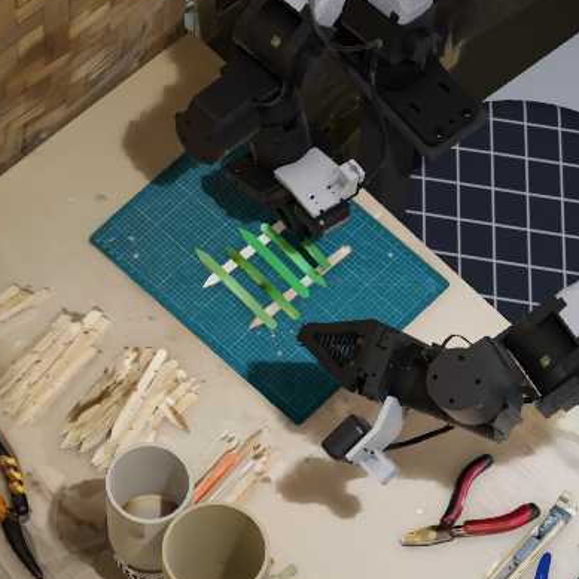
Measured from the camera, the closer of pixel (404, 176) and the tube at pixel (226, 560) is the tube at pixel (226, 560).
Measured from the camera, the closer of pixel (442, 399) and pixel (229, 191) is pixel (442, 399).
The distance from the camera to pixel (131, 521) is 2.69 m.
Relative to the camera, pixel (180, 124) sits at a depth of 2.83 m.
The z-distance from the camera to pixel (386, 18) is 2.96 m.
